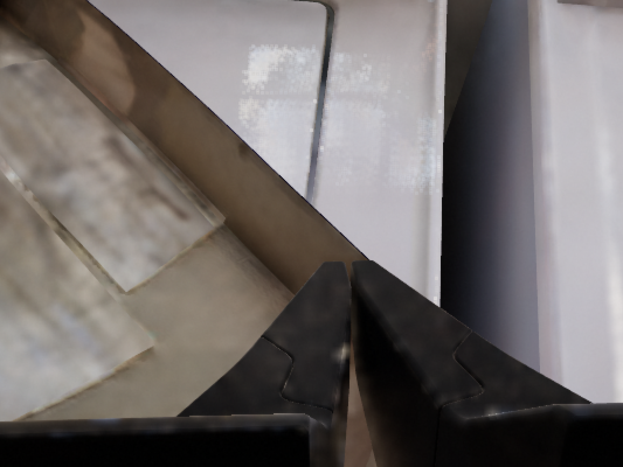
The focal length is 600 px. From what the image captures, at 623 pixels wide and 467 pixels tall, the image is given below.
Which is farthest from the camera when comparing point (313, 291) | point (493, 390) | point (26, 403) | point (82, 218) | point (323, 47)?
point (323, 47)

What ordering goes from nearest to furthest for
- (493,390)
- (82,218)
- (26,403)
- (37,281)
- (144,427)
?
(144,427) → (493,390) → (26,403) → (37,281) → (82,218)

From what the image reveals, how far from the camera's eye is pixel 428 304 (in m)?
0.09

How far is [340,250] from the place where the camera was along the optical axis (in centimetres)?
18.0

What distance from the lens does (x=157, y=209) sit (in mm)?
193

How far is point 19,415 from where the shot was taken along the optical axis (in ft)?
0.42

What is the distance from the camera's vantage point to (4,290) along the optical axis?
0.15 meters

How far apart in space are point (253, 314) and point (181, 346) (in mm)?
26

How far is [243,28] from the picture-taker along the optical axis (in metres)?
0.45

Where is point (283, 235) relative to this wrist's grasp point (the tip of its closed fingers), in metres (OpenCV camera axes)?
(-0.015, -0.010, 0.080)

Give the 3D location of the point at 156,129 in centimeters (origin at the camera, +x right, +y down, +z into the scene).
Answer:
(-5.5, -3.7, 21.6)

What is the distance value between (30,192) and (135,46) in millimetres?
64

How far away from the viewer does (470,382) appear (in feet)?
0.21

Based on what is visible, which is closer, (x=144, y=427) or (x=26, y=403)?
(x=144, y=427)

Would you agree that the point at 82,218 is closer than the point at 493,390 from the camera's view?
No

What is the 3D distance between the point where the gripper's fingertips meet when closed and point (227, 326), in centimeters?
7.0

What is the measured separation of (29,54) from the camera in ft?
0.75

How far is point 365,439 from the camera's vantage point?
0.537 ft

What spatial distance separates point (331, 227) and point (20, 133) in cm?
10.5

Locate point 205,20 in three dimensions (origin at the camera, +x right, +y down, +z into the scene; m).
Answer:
(-0.079, -0.158, 0.450)

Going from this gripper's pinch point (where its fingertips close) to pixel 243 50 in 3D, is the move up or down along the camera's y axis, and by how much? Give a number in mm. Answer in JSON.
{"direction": "up", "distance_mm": 142}

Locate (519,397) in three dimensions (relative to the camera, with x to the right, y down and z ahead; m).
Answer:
(0.021, 0.017, 0.061)

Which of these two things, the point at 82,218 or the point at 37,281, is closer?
the point at 37,281

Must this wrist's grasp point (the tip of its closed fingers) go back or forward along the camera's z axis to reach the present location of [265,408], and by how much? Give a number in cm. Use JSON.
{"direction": "back", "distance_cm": 5.2}

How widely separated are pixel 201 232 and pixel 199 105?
0.04 meters

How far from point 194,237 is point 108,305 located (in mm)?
40
